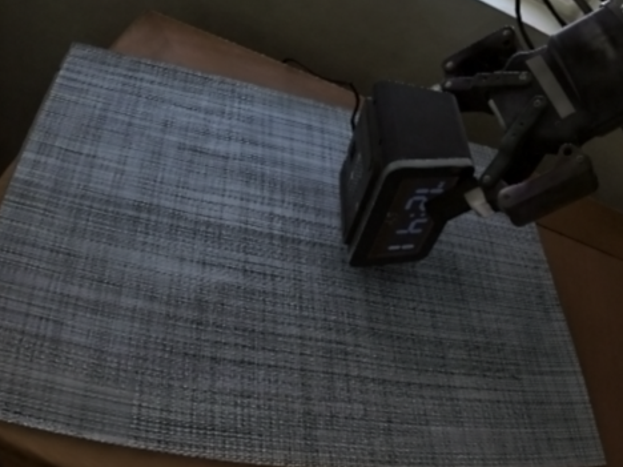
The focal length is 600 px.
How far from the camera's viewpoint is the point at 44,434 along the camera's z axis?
0.296 m

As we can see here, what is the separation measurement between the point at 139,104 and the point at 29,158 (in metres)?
0.106

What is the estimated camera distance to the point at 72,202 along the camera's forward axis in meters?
0.390

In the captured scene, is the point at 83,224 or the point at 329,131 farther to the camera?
the point at 329,131

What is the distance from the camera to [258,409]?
0.349 metres

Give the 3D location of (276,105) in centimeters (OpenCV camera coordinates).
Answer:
(-3.1, -11.1, 51.9)

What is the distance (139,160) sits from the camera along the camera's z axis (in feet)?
1.418

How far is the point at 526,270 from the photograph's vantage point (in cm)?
50.1

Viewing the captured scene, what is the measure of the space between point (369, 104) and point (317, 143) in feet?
0.425

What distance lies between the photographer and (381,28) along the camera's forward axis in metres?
0.607

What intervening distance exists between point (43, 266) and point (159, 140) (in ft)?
0.469

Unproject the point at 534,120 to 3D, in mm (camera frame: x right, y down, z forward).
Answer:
(134, -66, 342)

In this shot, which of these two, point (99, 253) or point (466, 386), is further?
point (466, 386)

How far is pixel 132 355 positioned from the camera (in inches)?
13.44

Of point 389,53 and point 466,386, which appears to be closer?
point 466,386

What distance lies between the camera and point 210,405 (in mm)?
340

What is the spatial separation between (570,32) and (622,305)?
11.92 inches
